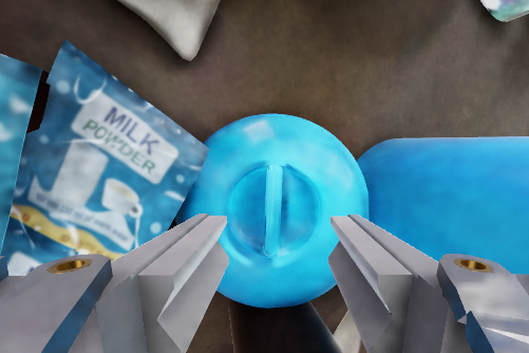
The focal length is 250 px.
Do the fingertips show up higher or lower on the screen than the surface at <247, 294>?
higher

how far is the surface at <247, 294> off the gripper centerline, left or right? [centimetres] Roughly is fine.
left 2 centimetres

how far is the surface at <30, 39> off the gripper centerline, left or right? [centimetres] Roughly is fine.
left 14 centimetres

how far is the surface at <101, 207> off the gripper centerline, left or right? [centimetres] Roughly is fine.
left 10 centimetres

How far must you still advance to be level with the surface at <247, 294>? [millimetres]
about 49 millimetres

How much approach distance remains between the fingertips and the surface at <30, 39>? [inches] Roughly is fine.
about 2 inches

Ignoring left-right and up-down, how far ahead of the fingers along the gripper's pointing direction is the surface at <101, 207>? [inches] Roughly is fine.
about 1 inch

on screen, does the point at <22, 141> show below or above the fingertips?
above

